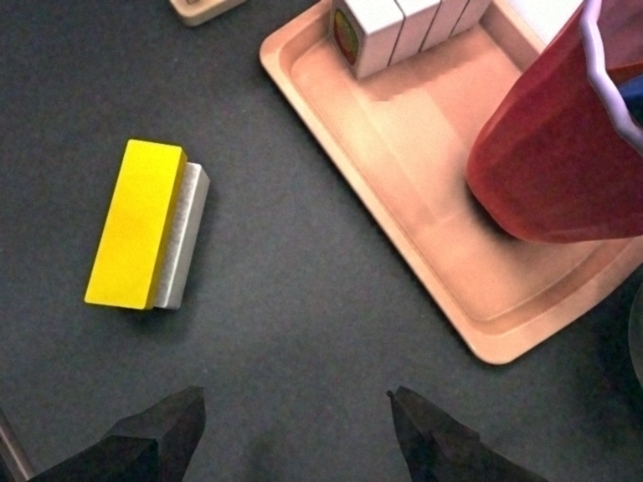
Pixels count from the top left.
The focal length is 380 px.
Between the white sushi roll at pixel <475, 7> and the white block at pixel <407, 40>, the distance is 46 mm.
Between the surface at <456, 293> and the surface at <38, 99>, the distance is 251 mm.
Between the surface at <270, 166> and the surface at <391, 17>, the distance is 96 mm.
